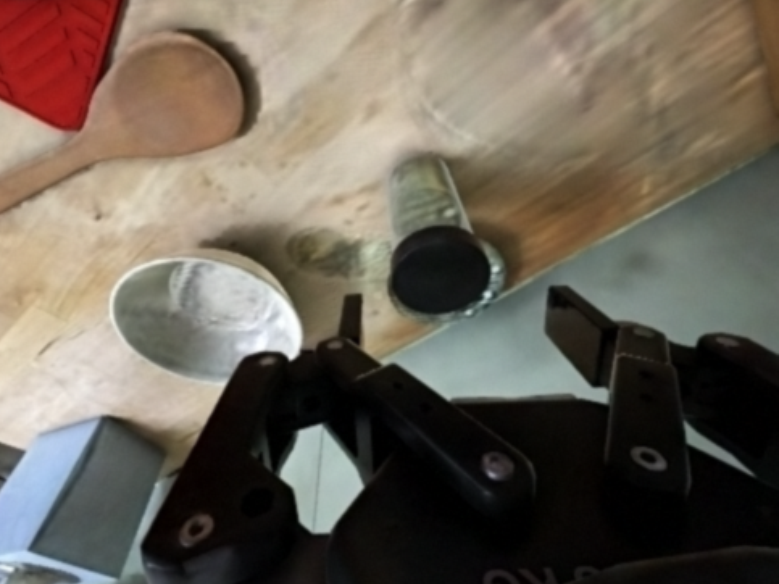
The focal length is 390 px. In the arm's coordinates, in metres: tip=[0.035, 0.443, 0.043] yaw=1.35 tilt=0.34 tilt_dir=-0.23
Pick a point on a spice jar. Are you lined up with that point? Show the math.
Spice jar: at (431, 200)
Where the gripper would land: (438, 260)
Offset right in the picture ≈ 0.002 m
Offset up in the picture ≈ 0.011 m
Picture right, in the arm's axes = (cos(yaw), sin(yaw)) = (cos(1.35), sin(1.35)) = (0.219, 0.976)
Picture up, in the arm's axes = (-sin(yaw), cos(yaw)) = (-0.976, 0.219)
Move = offset right · picture right + offset up · picture up = 0.002 · (0.219, 0.976) + 0.011 · (-0.976, 0.219) = (-0.010, 0.004) m
Goal = tip + move = (0.035, 0.443) + (-0.010, 0.004) = (0.025, 0.447) m
Distance to move = √((-0.010)² + 0.004²) = 0.011 m
Lined up (within 0.02 m)? 0.011 < 0.02, so yes
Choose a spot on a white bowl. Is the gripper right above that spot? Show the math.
White bowl: at (191, 305)
Where the gripper would land: (438, 260)
Offset right in the picture ≈ -0.193 m
Offset up in the picture ≈ -0.122 m
Picture right, in the arm's axes = (cos(yaw), sin(yaw)) = (cos(1.35), sin(1.35)) = (0.219, 0.976)
Picture up, in the arm's axes = (-sin(yaw), cos(yaw)) = (-0.976, 0.219)
Move = offset right · picture right + offset up · picture up = -0.193 · (0.219, 0.976) + (-0.122) · (-0.976, 0.219) = (0.077, -0.215) m
Goal = tip + move = (0.035, 0.443) + (0.077, -0.215) = (0.112, 0.228) m
Distance to move = √(0.077² + (-0.215)²) = 0.228 m
Lined up (within 0.02 m)? 0.228 ≥ 0.02, so no
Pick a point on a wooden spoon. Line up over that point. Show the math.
Wooden spoon: at (158, 76)
Where the gripper would land: (438, 260)
Offset right in the picture ≈ -0.155 m
Offset up in the picture ≈ 0.066 m
Picture right, in the arm's axes = (cos(yaw), sin(yaw)) = (cos(1.35), sin(1.35)) = (0.219, 0.976)
Picture up, in the arm's axes = (-sin(yaw), cos(yaw)) = (-0.976, 0.219)
Move = offset right · picture right + offset up · picture up = -0.155 · (0.219, 0.976) + 0.066 · (-0.976, 0.219) = (-0.098, -0.137) m
Goal = tip + move = (0.035, 0.443) + (-0.098, -0.137) = (-0.063, 0.306) m
Distance to move = √((-0.098)² + (-0.137)²) = 0.168 m
Lined up to begin with (within 0.02 m)? 0.168 ≥ 0.02, so no
